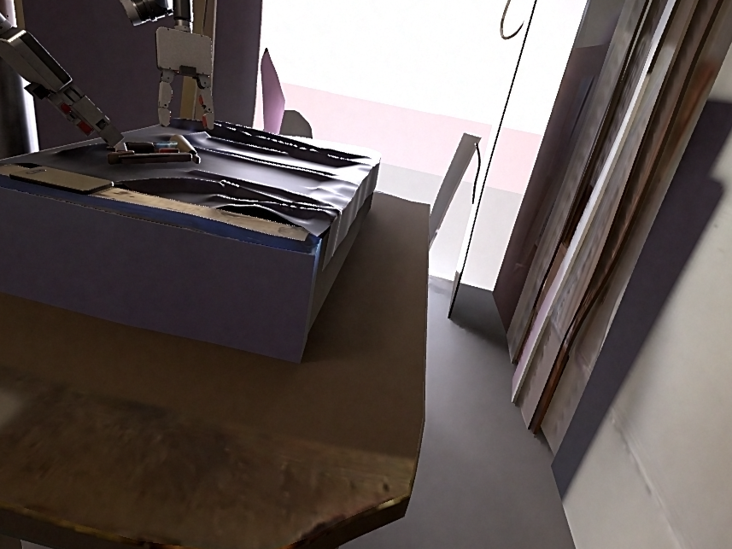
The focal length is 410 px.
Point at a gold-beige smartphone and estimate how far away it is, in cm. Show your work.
Pixel: (81, 186)
Opposite edges: (18, 170), (104, 189)
Span in pixels = √((104 − 18)² + (189 − 170)²) = 88 px
Actual span ≈ 17.4 cm
Distance from the camera = focal length × actual span / span in pixels = 410 × 17.4 / 88 = 81.1 cm
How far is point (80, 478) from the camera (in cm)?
55.5
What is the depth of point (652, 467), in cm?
119.0
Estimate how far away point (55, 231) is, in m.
0.80
